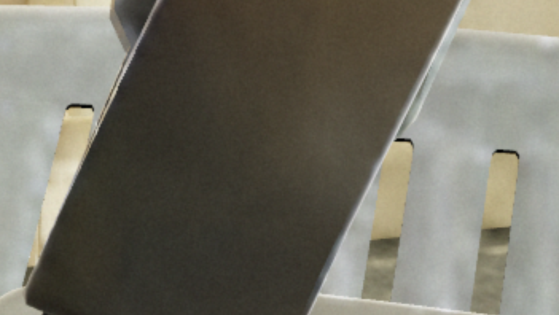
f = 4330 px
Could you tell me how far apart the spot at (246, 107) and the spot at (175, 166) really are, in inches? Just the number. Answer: 0.4
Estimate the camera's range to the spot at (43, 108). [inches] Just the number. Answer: 40.4
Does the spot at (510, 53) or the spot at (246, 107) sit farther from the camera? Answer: spot at (510, 53)
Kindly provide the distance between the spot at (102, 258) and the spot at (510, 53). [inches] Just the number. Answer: 24.6
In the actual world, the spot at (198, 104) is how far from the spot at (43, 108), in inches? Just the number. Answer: 23.8
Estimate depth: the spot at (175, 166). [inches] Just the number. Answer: 16.8
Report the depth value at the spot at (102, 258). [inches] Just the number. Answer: 17.1
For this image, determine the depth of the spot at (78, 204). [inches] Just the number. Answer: 17.0
